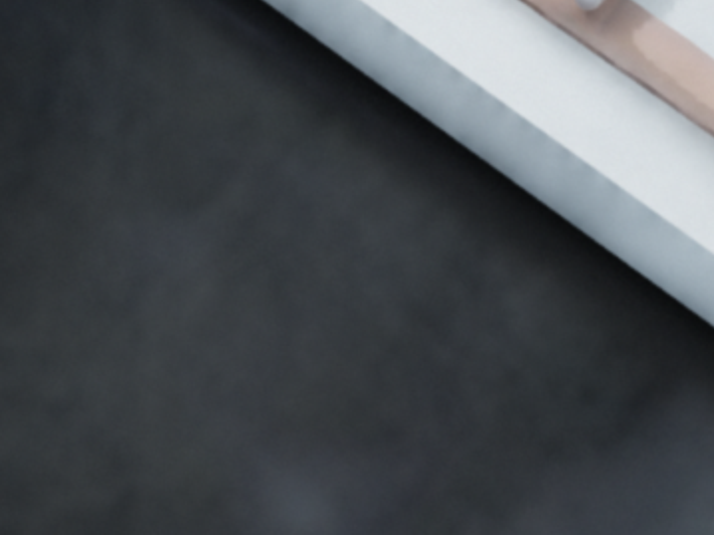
The distance from the camera to the spot at pixel (174,474) is 247 millimeters.
Measured from the camera, the spot at pixel (158,416) is 251 millimeters away.
Looking through the camera, the spot at pixel (458,104) is about 291 millimeters away.
The picture puts the spot at pixel (183,88) at a depth of 288 millimeters.
